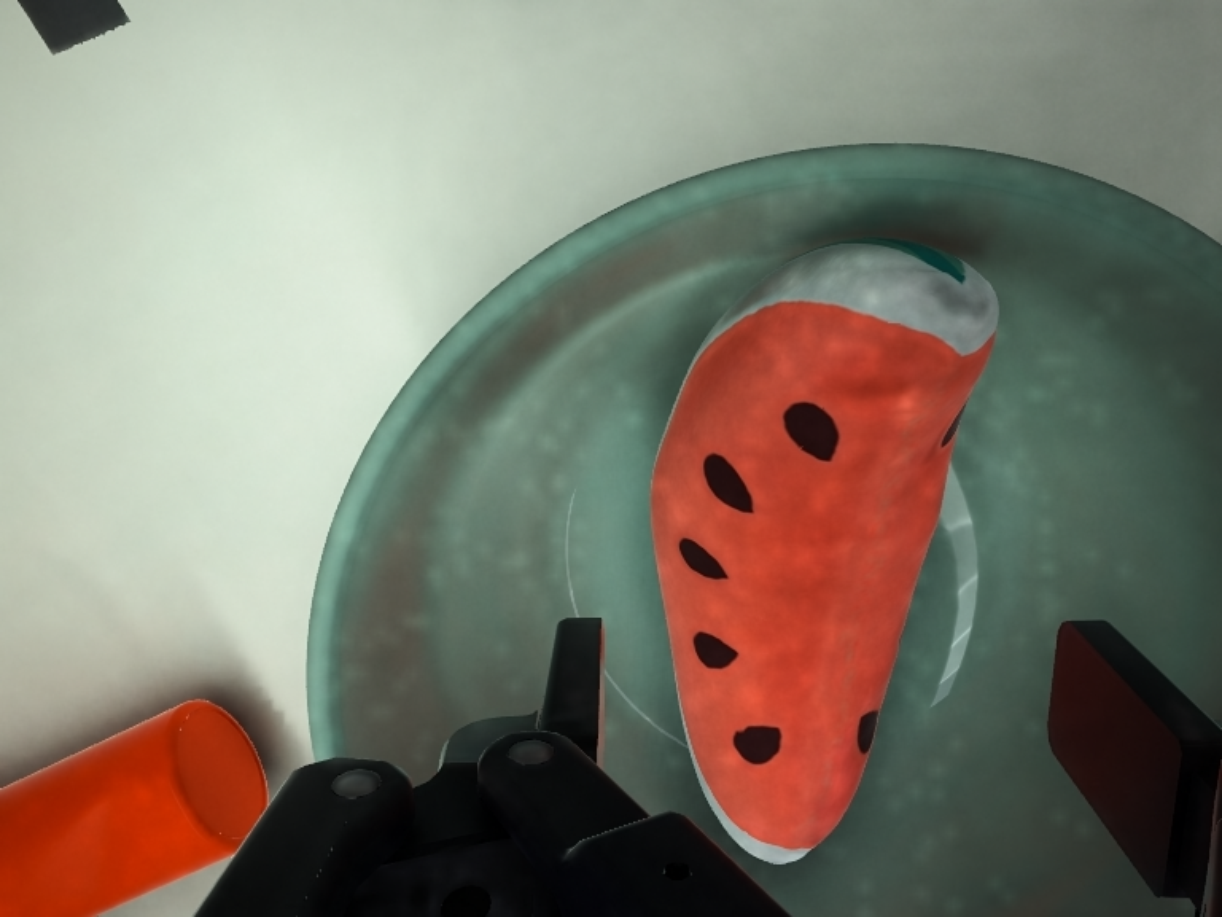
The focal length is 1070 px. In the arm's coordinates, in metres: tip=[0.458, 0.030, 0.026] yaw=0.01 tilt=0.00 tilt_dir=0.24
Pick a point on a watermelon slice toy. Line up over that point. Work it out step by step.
Watermelon slice toy: at (758, 618)
Where the gripper would land: (799, 603)
Error right in the picture ≈ -0.006 m
Error up in the picture ≈ -0.005 m
Picture right, in the arm's axes = (cos(yaw), sin(yaw)) = (cos(0.01), sin(0.01)) = (1.000, 0.010)
Picture up, in the arm's axes = (-sin(yaw), cos(yaw)) = (-0.010, 1.000)
Move = error right × picture right + error up × picture up = -0.006 × (1.000, 0.010) + (-0.005) × (-0.010, 1.000) = (-0.006, -0.005) m
New position = tip + move = (0.458, 0.030) + (-0.006, -0.005) = (0.452, 0.025) m
Distance to move = √((-0.006)² + (-0.005)²) = 0.008 m
Already lined up (within 0.02 m)? 0.008 < 0.02, so yes
